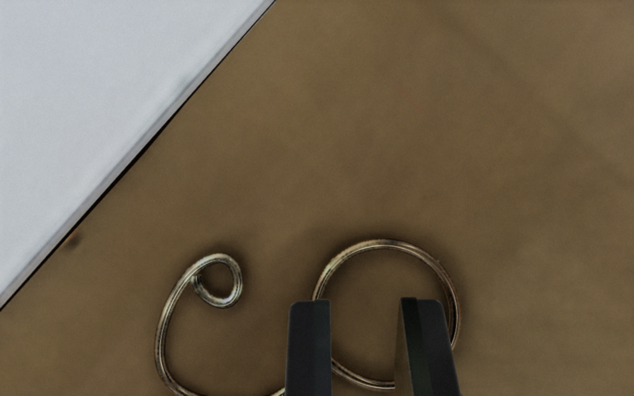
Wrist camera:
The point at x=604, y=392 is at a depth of 6 inches.
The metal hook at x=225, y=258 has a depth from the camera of 6 inches.
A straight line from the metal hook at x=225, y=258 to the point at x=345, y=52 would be 2 inches long.
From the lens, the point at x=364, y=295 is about 6 inches away.
